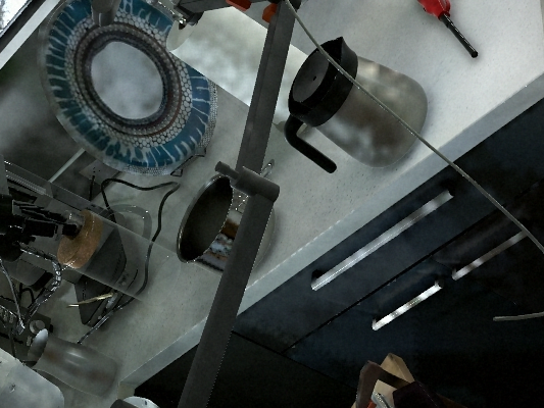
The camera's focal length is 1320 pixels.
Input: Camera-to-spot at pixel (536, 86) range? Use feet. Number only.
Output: 6.1
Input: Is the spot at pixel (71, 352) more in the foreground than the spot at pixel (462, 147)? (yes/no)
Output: No
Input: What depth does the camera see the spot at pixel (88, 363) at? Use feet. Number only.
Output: 8.3
